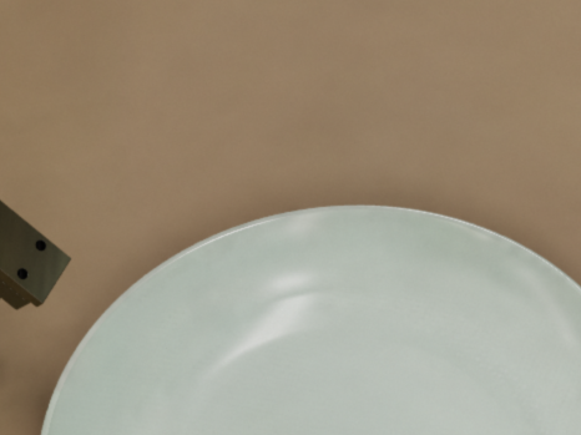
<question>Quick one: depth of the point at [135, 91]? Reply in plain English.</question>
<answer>Roughly 86.2 cm from the viewpoint.</answer>
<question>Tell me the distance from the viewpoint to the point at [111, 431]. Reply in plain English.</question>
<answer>The depth is 75.1 cm.</answer>
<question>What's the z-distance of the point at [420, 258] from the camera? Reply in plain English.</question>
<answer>Estimated at 78.1 cm.</answer>
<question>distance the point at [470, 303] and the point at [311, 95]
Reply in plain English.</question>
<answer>Estimated: 12.2 cm.</answer>
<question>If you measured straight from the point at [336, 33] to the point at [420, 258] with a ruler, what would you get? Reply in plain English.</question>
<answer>My estimate is 12.7 cm.</answer>
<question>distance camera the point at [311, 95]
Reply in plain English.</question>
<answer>The point at [311, 95] sits about 85.4 cm away.</answer>
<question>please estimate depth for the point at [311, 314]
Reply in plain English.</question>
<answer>Maybe 78.2 cm.</answer>
